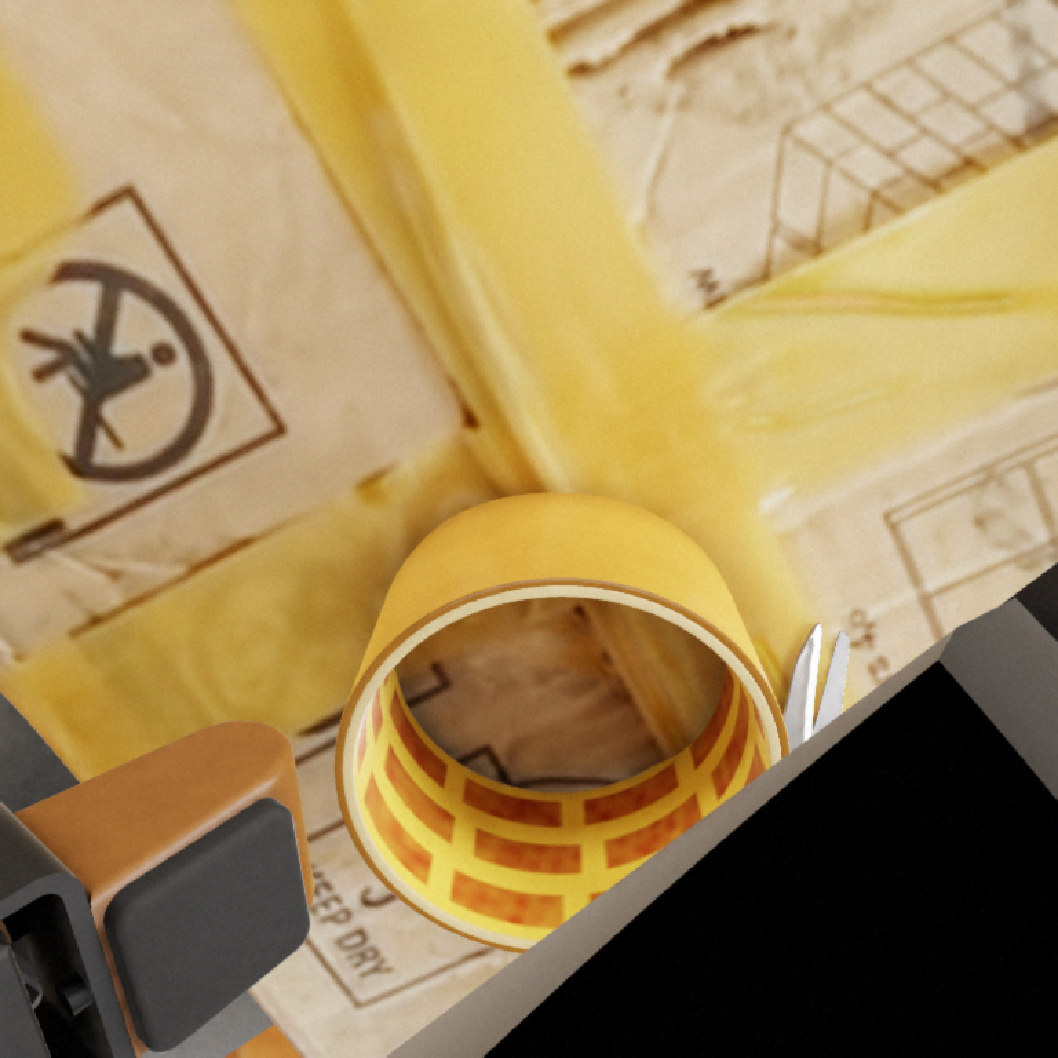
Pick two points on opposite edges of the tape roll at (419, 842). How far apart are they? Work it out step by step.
Physical size ≈ 8.6 cm
Opposite edges: (350, 837), (714, 564)
Size in the image = √((714 − 350)² + (837 − 564)²) = 455 px
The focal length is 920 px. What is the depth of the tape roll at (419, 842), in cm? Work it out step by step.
Depth = focal length × physical size / size in the image = 920 × 8.6 / 455 = 17.4 cm
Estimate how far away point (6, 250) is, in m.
0.176
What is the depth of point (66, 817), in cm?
10.0
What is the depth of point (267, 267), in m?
0.179
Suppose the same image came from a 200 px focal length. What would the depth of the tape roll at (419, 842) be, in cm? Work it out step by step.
Depth = focal length × physical size / size in the image = 200 × 8.6 / 455 = 3.8 cm
